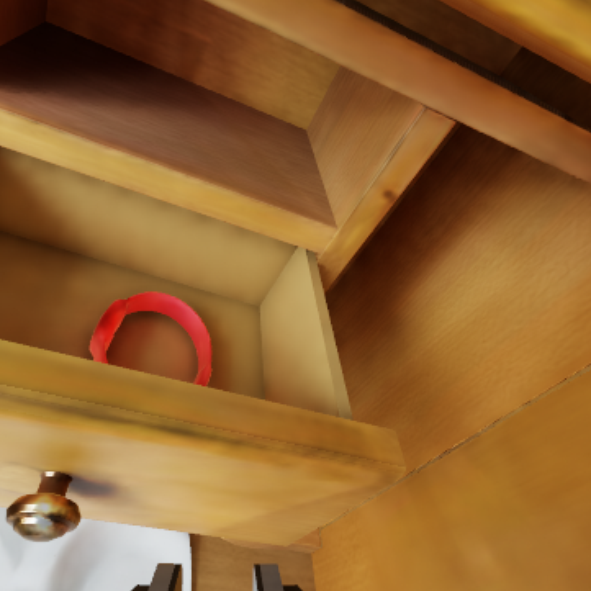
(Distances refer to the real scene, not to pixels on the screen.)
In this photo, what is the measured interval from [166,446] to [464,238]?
0.251 m

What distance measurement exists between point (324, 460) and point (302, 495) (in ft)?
0.073

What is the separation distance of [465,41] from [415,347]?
0.213m

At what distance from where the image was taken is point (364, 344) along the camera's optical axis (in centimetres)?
36.6

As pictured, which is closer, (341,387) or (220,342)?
(341,387)

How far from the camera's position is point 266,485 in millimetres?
139

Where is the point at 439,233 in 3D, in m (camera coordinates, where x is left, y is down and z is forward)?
(-0.103, -0.048, 0.321)

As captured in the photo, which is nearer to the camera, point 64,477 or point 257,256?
point 64,477

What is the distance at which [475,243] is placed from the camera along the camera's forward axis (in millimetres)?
288

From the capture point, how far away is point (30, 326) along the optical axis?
18.1 cm

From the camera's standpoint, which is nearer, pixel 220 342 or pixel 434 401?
pixel 220 342

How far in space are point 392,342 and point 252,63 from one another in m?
0.232

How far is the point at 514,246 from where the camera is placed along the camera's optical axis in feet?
0.859

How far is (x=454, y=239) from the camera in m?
0.306

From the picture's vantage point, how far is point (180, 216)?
8.58 inches

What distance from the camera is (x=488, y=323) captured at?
10.36 inches

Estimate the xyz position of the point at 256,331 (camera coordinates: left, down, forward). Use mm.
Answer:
(27, 22, 257)

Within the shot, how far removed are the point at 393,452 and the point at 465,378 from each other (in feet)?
0.445

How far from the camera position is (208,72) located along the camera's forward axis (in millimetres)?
274

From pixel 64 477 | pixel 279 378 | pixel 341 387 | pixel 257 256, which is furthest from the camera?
pixel 257 256

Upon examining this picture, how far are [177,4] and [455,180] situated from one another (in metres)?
0.231

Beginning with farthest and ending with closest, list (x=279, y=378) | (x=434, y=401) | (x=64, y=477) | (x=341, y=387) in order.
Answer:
(x=434, y=401), (x=279, y=378), (x=341, y=387), (x=64, y=477)

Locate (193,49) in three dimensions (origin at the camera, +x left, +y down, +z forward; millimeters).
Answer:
(71, -170, 263)
